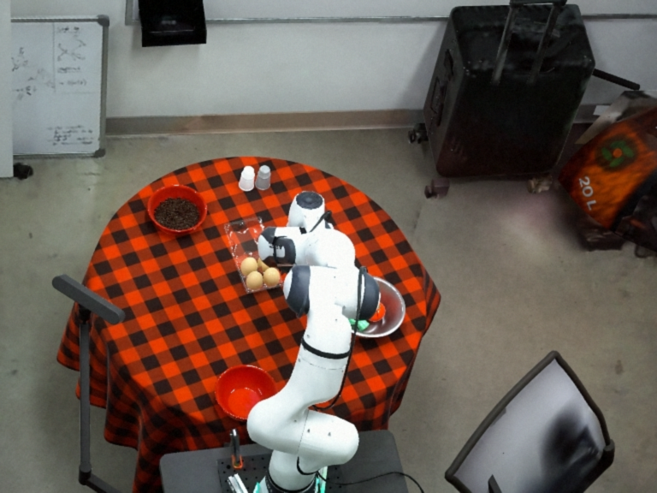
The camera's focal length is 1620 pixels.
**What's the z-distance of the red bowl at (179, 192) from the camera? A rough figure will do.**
4.5 m

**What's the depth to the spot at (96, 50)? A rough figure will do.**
5.2 m

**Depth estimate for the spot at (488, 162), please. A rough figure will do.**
5.6 m

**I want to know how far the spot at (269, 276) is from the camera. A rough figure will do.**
4.3 m

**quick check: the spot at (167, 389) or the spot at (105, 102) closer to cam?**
the spot at (167, 389)

